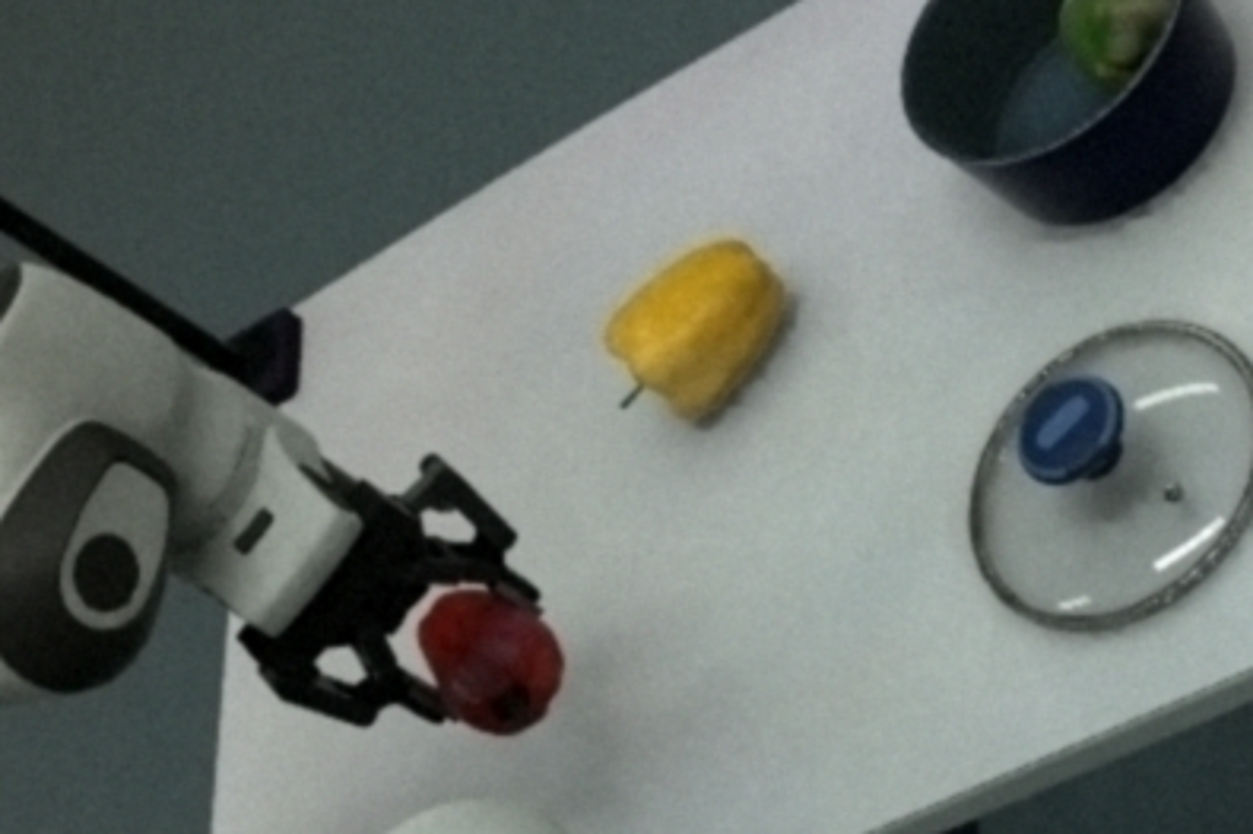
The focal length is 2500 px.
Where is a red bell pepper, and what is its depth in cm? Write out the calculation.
Position in the image: (518, 680)
Edge pixels: (418, 625), (552, 697)
Span in the image = sqrt((552 - 418)^2 + (697 - 625)^2) = 152 px
True span ≈ 8.1 cm
Depth = focal length * true span / span in the image = 2500 * 8.1 / 152 = 133.2 cm
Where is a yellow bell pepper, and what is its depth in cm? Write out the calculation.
Position in the image: (712, 321)
Edge pixels: (619, 405), (764, 260)
Span in the image = sqrt((764 - 619)^2 + (405 - 260)^2) = 205 px
True span ≈ 11.6 cm
Depth = focal length * true span / span in the image = 2500 * 11.6 / 205 = 141.5 cm
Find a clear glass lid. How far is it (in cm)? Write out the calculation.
Position in the image: (1159, 508)
Edge pixels: (997, 599), (1242, 354)
Span in the image = sqrt((1242 - 997)^2 + (599 - 354)^2) = 346 px
True span ≈ 17.1 cm
Depth = focal length * true span / span in the image = 2500 * 17.1 / 346 = 123.6 cm
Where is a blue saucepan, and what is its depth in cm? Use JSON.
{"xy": [1118, 160], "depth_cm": 128.6}
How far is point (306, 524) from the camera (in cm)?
109.0
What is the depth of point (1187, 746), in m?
2.062
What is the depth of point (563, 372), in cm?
153.4
